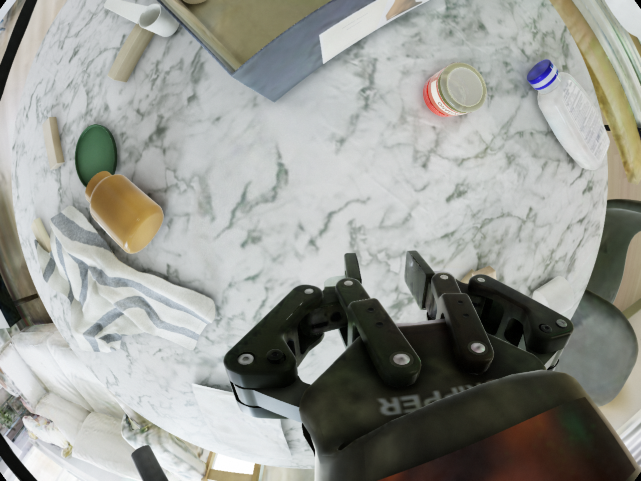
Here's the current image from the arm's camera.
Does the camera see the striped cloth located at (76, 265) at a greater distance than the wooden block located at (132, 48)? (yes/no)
yes
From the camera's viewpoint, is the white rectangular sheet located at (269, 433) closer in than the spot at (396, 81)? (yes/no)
no
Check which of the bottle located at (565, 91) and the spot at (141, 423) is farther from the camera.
the spot at (141, 423)
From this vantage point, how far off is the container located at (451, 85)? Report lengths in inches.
~7.0 inches
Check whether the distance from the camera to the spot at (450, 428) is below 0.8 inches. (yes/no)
no
